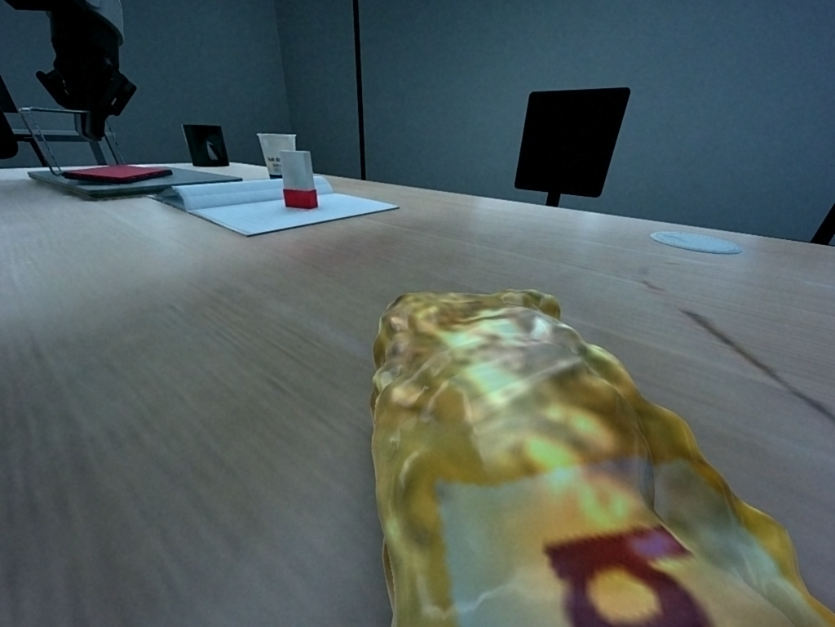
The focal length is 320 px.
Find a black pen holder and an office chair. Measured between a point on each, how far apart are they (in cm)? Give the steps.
Black pen holder: at (212, 147), depth: about 84.6 cm
Office chair: at (558, 162), depth: about 157.2 cm
Difference across the image: about 126.7 cm
Depth difference = 157.2 - 84.6 = 72.6 cm
Total distance = sqrt(difference across the image^2 + depth difference^2) = sqrt(126.7^2 + 72.6^2) = 146.0 cm
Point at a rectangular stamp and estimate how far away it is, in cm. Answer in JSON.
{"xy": [306, 195], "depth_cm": 39.3}
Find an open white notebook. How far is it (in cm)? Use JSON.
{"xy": [254, 206], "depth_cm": 40.7}
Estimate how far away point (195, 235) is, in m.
0.300
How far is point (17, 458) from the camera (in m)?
0.095
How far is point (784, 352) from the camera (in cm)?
15.7
